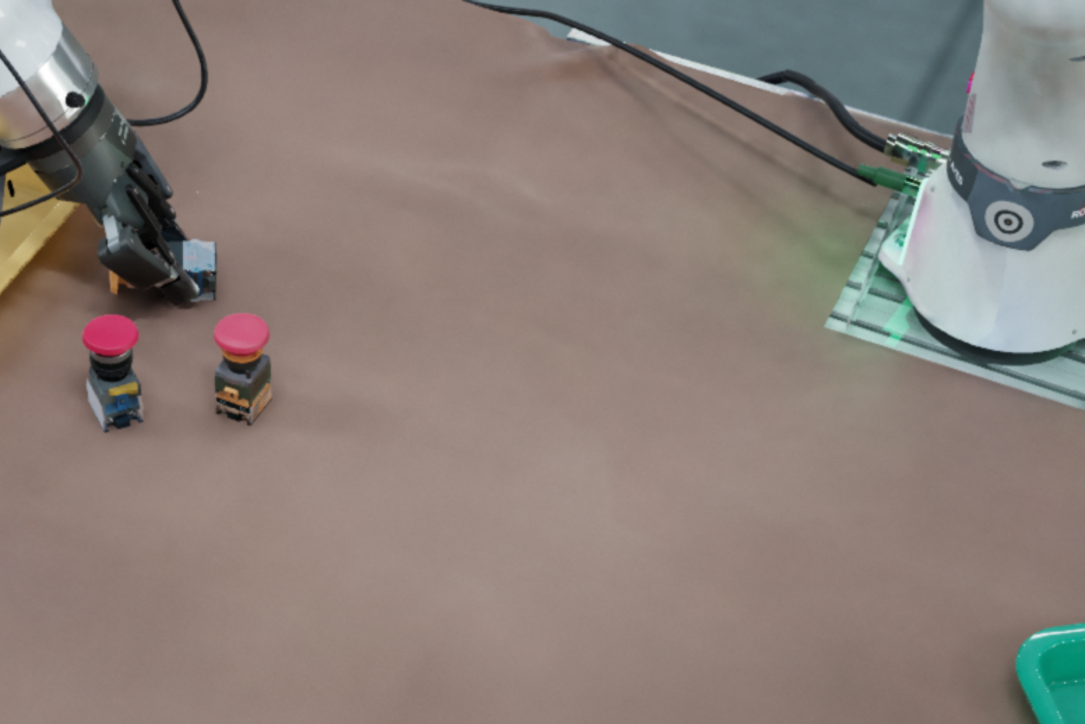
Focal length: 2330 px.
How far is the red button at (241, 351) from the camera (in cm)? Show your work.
Physical span ≈ 7.9 cm
Opposite edges: (241, 313), (243, 420)
Span in pixels = sqrt((243 - 241)^2 + (420 - 313)^2) = 107 px
Depth = focal length * physical span / span in pixels = 2330 * 7.9 / 107 = 172.0 cm
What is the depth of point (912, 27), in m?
3.354
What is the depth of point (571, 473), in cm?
162.0
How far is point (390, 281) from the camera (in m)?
1.764
